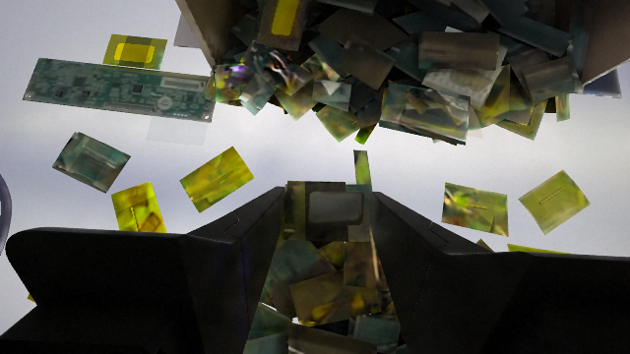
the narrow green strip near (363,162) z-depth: 15.7 cm
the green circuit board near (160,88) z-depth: 16.5 cm
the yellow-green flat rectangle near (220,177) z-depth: 15.3 cm
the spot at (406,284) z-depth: 7.4 cm
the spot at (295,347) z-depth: 11.4 cm
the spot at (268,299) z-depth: 12.8 cm
